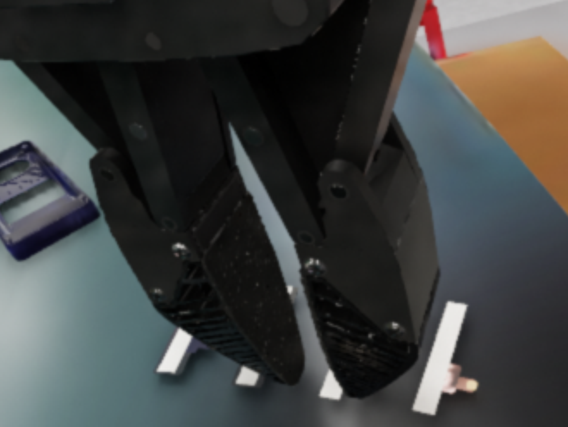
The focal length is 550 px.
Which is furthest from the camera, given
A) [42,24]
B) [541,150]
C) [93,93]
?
[541,150]

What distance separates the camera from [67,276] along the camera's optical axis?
263 millimetres

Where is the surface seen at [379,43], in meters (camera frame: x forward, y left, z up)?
(0.085, -0.015, 0.026)

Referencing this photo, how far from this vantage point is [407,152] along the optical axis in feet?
0.39

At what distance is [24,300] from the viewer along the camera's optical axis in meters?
0.26

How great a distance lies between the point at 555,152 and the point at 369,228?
19.69 inches

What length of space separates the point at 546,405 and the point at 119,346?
0.512 feet

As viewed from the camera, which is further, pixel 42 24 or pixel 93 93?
pixel 93 93

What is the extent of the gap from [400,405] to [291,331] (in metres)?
0.04

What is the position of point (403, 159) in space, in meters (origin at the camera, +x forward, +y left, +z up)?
(0.118, -0.026, 0.012)

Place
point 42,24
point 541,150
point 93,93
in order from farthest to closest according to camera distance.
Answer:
point 541,150 > point 93,93 > point 42,24

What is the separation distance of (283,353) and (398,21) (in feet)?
0.39

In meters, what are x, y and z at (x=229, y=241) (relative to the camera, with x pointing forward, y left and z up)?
(0.145, 0.013, -0.008)

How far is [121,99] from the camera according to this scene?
0.11m

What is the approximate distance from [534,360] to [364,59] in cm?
12.6

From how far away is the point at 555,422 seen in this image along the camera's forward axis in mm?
148

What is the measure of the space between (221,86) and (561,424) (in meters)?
0.13

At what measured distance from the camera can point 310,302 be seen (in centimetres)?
13.0

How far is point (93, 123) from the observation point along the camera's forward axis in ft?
0.41

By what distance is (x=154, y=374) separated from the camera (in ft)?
0.67

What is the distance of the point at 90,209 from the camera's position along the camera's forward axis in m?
0.29
